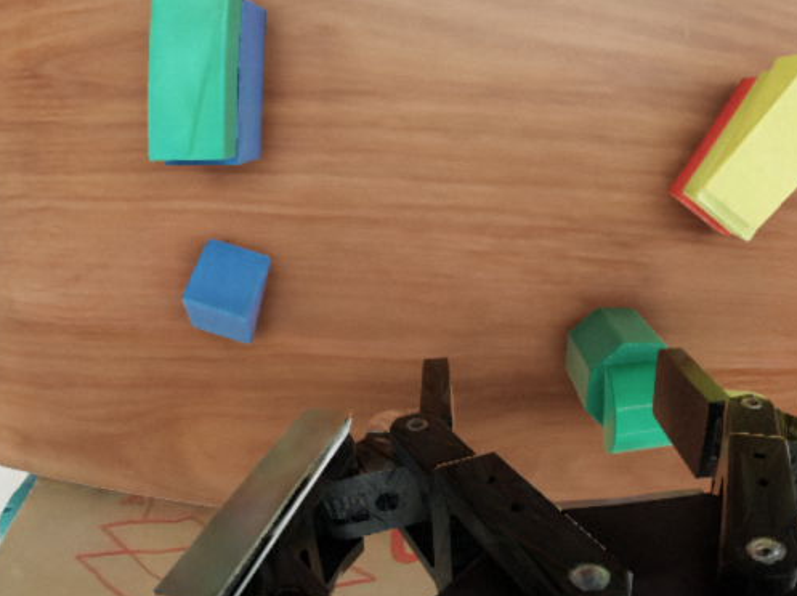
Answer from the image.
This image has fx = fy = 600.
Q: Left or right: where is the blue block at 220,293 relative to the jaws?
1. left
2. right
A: 1. left
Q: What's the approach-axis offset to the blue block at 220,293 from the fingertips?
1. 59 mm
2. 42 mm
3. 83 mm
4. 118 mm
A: 1. 59 mm
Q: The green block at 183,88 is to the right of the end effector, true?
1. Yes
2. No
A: 2. No
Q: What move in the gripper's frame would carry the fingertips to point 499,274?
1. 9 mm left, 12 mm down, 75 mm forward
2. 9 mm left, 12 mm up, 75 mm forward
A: 2. 9 mm left, 12 mm up, 75 mm forward
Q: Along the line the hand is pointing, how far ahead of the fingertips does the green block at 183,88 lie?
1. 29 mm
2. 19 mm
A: 1. 29 mm
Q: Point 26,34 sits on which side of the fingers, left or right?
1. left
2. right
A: 1. left
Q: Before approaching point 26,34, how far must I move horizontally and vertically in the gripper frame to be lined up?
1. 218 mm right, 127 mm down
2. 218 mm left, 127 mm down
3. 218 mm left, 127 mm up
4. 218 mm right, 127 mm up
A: 3. 218 mm left, 127 mm up
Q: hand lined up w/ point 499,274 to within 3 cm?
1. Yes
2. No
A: 1. Yes
